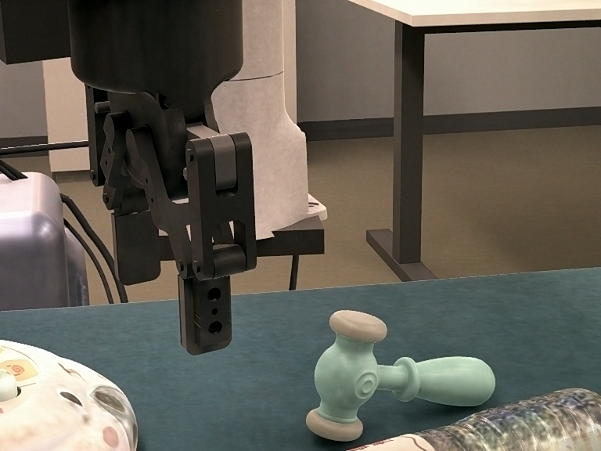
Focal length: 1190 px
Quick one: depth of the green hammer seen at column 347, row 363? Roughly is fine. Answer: 69 cm
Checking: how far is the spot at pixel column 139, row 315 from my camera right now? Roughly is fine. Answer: 91 cm
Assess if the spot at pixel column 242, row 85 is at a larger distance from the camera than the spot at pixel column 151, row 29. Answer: yes
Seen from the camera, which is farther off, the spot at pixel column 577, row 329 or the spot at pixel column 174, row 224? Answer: the spot at pixel column 577, row 329
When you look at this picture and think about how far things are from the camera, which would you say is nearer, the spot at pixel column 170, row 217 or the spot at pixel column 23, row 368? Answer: the spot at pixel column 170, row 217
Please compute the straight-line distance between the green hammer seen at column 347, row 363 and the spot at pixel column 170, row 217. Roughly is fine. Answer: 22 cm
